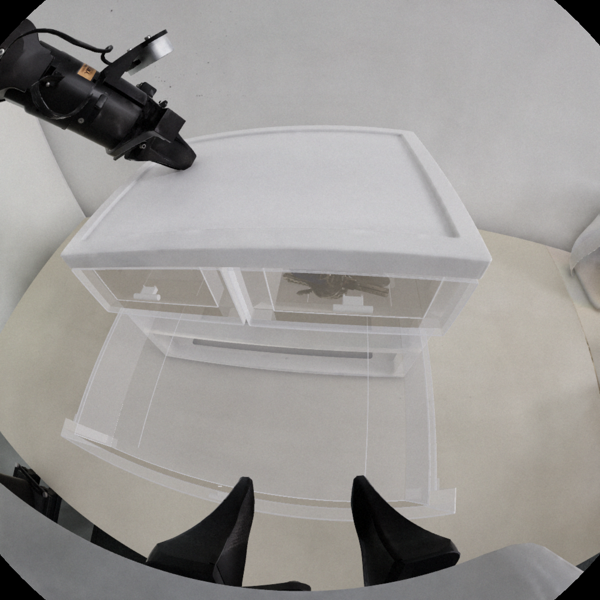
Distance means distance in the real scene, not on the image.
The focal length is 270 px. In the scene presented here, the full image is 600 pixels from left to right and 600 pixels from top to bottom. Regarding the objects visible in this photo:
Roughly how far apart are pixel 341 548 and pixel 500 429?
255 mm

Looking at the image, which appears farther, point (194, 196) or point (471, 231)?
point (194, 196)

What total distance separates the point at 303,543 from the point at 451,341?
33.8 centimetres

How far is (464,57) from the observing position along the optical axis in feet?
0.84

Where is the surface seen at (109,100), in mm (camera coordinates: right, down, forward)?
(-150, -156, 134)

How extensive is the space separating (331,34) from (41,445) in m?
0.85

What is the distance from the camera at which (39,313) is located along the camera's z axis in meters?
0.46

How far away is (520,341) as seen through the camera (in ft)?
1.12

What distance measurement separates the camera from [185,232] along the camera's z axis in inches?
6.74

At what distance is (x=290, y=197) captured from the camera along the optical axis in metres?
0.19

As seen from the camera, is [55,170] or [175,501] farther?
[55,170]

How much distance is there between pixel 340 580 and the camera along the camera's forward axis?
18.3 centimetres

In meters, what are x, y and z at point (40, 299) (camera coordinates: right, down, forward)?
(-0.689, -0.001, 0.486)

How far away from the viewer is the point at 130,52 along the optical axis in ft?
0.40

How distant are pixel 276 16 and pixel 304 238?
439 millimetres

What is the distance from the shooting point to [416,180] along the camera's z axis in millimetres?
204

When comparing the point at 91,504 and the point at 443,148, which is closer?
the point at 91,504

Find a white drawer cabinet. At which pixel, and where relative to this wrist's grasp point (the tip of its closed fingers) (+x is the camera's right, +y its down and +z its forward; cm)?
(330, 272), offset (1.7, -11.5, 4.9)
